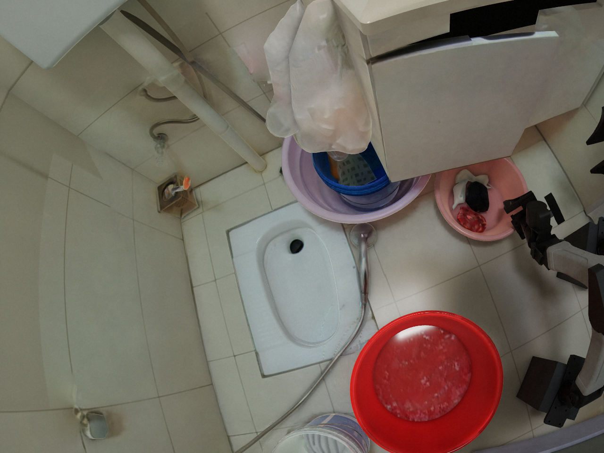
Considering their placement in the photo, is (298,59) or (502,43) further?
(298,59)

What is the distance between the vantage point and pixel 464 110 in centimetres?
48.0

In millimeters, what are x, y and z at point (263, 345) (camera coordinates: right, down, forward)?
(-137, 419, 1030)

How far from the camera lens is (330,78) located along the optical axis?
467mm

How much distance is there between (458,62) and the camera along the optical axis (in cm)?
37.4

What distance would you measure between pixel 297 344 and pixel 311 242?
413 mm

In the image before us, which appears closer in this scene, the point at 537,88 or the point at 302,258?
the point at 537,88

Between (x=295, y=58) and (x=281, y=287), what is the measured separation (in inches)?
36.10

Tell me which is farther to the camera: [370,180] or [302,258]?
[302,258]

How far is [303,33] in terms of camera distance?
0.413 meters

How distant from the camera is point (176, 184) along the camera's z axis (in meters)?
1.161

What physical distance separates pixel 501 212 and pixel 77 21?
1275 mm

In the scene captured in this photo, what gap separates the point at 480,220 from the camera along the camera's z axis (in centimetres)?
86.9

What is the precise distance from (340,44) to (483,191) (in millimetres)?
731

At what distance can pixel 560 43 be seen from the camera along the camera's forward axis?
0.306m

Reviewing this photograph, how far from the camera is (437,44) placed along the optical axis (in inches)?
13.76

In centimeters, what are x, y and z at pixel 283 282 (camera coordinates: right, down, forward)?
(-7.2, 22.4, 121.8)
